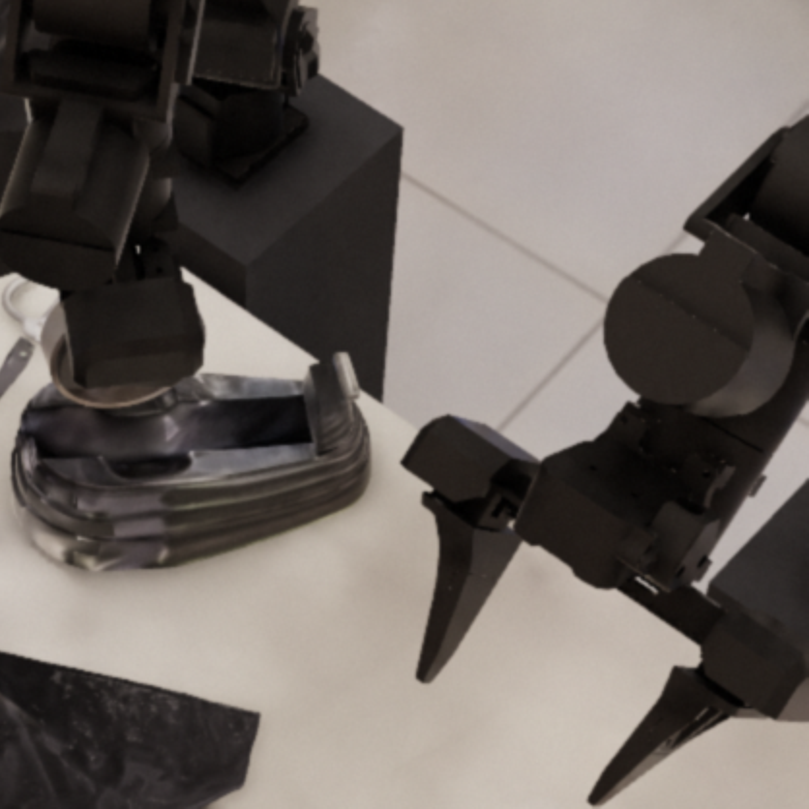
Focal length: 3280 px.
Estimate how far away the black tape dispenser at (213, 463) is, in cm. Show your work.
Physical span ≈ 19.2 cm
Edge pixels: (12, 484), (371, 448)
Apparent span = sqrt((371 - 12)^2 + (484 - 448)^2) = 361 px
Depth = focal length * physical span / apparent span = 3280 * 19.2 / 361 = 174.4 cm
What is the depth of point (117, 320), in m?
1.516
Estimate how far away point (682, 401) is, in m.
1.213
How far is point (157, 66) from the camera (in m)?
1.467
